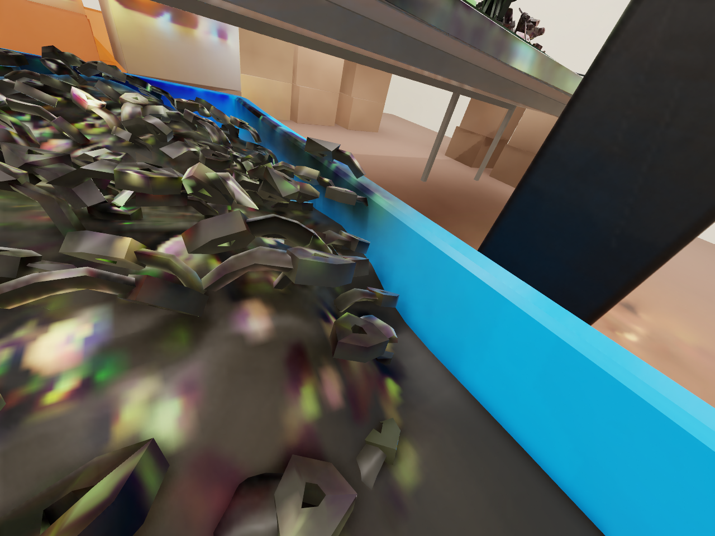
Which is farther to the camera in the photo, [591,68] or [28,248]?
[591,68]

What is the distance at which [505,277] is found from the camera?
0.350 ft

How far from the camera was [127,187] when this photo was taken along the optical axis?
86 millimetres

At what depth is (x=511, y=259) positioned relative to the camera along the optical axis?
386 mm

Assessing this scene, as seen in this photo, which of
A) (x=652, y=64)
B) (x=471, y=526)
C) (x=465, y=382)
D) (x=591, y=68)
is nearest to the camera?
(x=471, y=526)

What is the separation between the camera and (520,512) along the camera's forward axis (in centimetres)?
8.6

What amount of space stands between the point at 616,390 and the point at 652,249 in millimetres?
315

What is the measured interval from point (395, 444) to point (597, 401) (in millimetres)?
66

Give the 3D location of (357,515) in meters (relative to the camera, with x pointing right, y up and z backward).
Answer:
(0.000, -0.066, -0.068)

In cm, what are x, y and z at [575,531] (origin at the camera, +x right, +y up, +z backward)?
(7.3, -8.8, -8.5)

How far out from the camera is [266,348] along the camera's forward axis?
7.8 cm

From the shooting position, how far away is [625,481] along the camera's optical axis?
8.0 cm

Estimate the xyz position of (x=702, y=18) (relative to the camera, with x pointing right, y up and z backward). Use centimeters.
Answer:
(29.8, 21.5, -22.1)

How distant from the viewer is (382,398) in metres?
0.101

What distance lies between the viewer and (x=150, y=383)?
0.211 ft

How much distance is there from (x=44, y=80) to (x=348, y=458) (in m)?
0.312

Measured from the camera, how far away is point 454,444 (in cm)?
9.9

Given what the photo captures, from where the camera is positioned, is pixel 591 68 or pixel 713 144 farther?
pixel 591 68

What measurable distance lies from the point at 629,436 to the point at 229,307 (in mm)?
129

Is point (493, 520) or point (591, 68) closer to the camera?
point (493, 520)

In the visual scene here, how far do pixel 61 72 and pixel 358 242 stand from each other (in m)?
0.293

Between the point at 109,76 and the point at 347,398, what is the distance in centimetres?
34.0

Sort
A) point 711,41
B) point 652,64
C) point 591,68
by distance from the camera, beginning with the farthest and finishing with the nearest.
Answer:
point 591,68
point 652,64
point 711,41
